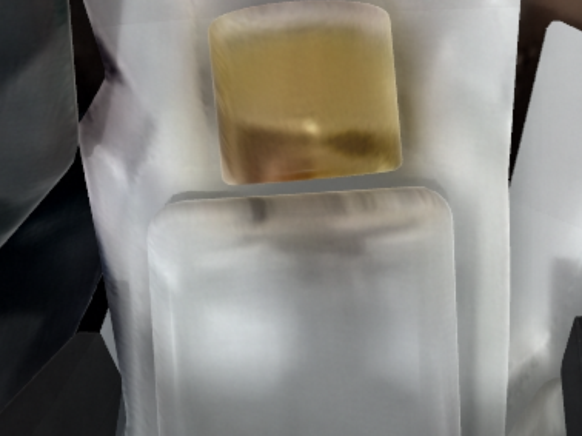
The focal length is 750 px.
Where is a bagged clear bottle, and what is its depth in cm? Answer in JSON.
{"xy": [311, 176], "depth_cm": 9.9}
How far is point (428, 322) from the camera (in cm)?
10.6
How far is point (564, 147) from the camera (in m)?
0.120
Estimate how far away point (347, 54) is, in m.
0.100
